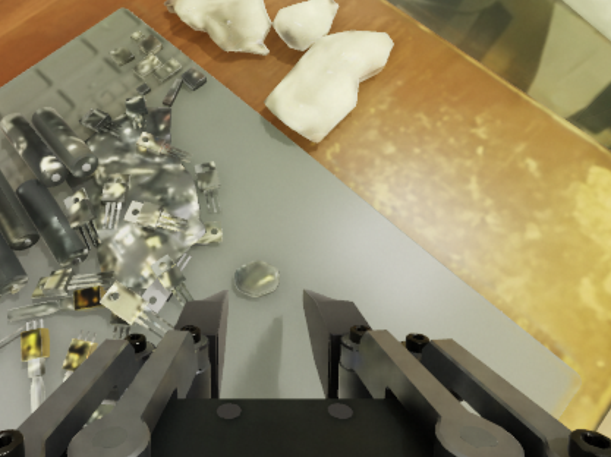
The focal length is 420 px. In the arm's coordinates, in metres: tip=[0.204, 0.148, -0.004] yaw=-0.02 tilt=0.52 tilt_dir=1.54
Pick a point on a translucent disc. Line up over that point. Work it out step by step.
Translucent disc: at (248, 281)
Going straight down, the gripper lands at: (263, 301)
Error right in the picture: about -0.006 m
Error up in the picture: about 0.007 m
Picture right, in the arm's axes = (cos(yaw), sin(yaw)) = (cos(-0.02), sin(-0.02)) = (1.000, -0.020)
Picture up, in the arm's axes = (-sin(yaw), cos(yaw)) = (0.020, 1.000)
Move = error right * picture right + error up * picture up = -0.006 * (1.000, -0.020) + 0.007 * (0.020, 1.000) = (-0.006, 0.007) m
Goal = tip + move = (0.204, 0.148) + (-0.006, 0.007) = (0.198, 0.155) m
Distance to move = sqrt((-0.006)^2 + 0.007^2) = 0.009 m
Lined up before moving (within 0.02 m)? 0.009 < 0.02, so yes
